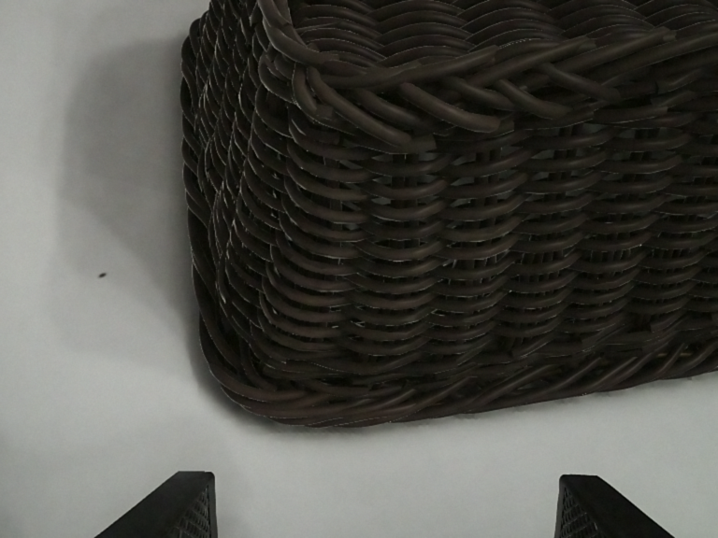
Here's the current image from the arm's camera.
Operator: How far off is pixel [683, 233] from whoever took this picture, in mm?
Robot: around 191mm
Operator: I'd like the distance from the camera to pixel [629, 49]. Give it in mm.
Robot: around 150mm
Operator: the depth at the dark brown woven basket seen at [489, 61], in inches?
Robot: around 6in
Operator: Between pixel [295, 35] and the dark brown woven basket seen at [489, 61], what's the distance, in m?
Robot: around 0.04m
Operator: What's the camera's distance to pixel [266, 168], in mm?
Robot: around 177mm
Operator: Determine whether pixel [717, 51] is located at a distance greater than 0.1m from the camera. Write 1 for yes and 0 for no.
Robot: 1
